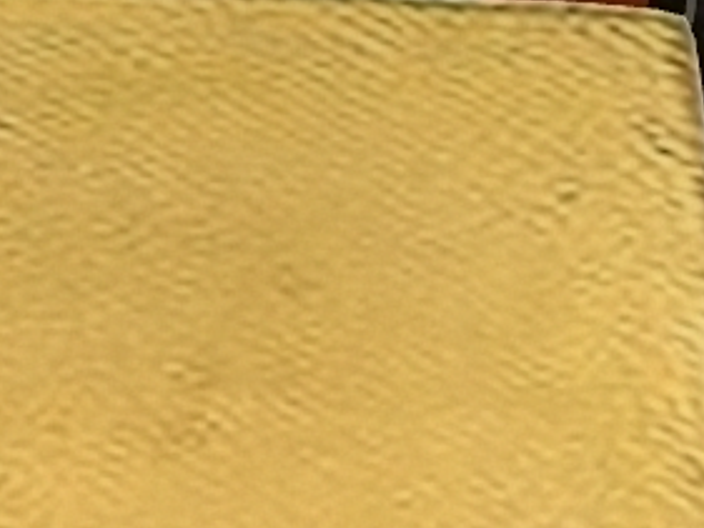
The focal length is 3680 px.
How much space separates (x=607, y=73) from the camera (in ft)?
1.224

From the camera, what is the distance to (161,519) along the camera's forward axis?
329mm

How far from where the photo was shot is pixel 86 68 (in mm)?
367

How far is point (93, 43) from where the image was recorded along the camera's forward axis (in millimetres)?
369

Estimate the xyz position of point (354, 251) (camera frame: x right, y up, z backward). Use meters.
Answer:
(0.000, 0.001, -0.354)

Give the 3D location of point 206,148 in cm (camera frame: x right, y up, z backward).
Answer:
(-1.4, 1.1, -36.1)

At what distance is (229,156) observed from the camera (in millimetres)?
360

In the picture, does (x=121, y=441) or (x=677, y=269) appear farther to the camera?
(x=677, y=269)

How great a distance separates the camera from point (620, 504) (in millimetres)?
336

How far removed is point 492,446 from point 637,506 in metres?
0.014

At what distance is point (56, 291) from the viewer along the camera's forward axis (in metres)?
0.346

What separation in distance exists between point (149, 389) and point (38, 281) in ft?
0.054

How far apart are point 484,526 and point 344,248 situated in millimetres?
35

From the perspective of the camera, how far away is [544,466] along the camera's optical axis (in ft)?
1.109

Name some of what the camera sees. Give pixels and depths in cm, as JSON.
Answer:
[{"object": "yellow cloth", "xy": [103, 391], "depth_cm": 33.8}]

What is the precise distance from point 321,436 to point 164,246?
27mm
